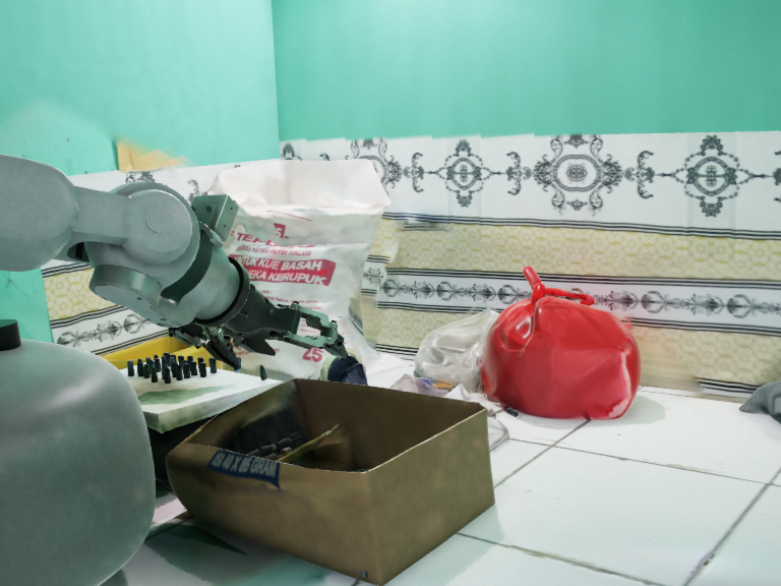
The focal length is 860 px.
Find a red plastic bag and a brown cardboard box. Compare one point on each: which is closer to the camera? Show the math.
Red plastic bag: pixel (564, 372), depth ≈ 142.0 cm
Brown cardboard box: pixel (424, 434), depth ≈ 119.6 cm
Compare the depths: 119.6 < 142.0
Answer: brown cardboard box
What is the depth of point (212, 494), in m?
1.08
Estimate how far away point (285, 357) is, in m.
1.77
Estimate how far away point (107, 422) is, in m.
0.90
